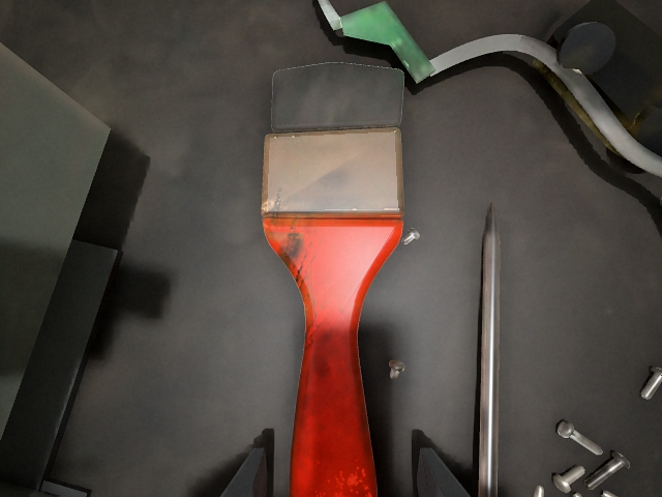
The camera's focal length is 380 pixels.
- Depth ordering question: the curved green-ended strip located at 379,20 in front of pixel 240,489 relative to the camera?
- Nope
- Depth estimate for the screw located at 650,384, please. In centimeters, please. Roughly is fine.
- Roughly 12 centimeters
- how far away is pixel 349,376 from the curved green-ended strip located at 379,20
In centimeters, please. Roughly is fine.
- Roughly 12 centimeters
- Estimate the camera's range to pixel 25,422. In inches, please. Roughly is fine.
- Roughly 5 inches
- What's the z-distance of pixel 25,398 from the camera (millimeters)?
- Roughly 128 millimeters
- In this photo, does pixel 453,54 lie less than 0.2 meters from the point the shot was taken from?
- Yep
